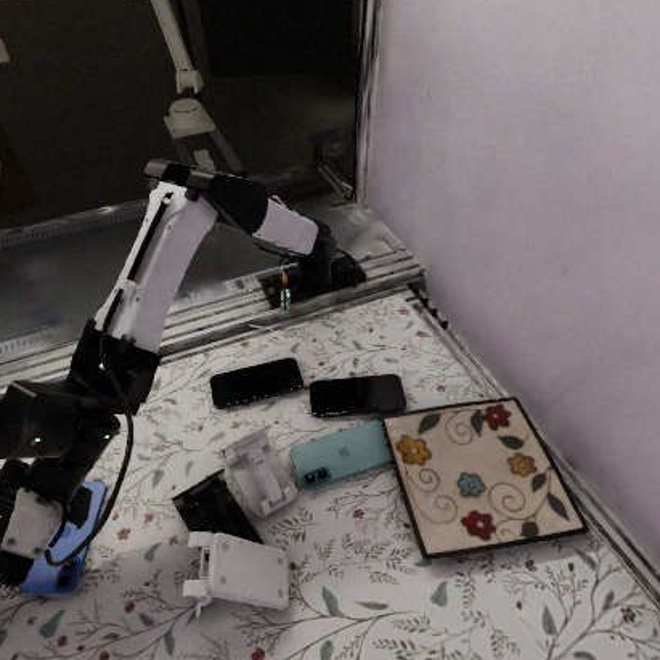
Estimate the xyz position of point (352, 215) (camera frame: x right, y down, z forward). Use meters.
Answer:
(0.047, -0.259, 1.109)

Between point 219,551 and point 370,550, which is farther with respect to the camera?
point 370,550

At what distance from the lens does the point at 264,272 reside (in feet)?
3.145

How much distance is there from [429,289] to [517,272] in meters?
0.272

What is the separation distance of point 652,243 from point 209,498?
56.4 centimetres

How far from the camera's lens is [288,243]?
74.0 cm

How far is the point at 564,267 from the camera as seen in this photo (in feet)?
2.095

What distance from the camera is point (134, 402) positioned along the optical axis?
48.5 cm

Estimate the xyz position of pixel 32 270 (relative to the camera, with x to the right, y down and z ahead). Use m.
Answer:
(-0.639, -0.124, 0.975)

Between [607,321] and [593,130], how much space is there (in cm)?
22.0

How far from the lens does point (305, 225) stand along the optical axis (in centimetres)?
76.8

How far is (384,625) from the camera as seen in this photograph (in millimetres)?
511

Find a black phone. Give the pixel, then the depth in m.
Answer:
[341,395], 0.731 m

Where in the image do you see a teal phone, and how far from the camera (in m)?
(360,458), 0.654 m

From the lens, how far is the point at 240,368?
785 millimetres

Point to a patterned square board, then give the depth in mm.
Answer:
(500,487), 624 mm

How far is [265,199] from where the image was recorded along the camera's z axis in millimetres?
600

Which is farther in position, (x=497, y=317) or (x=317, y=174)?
(x=317, y=174)

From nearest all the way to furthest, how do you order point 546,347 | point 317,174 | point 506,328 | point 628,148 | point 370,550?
point 628,148 → point 370,550 → point 546,347 → point 506,328 → point 317,174

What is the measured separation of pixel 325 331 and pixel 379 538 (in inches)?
14.99
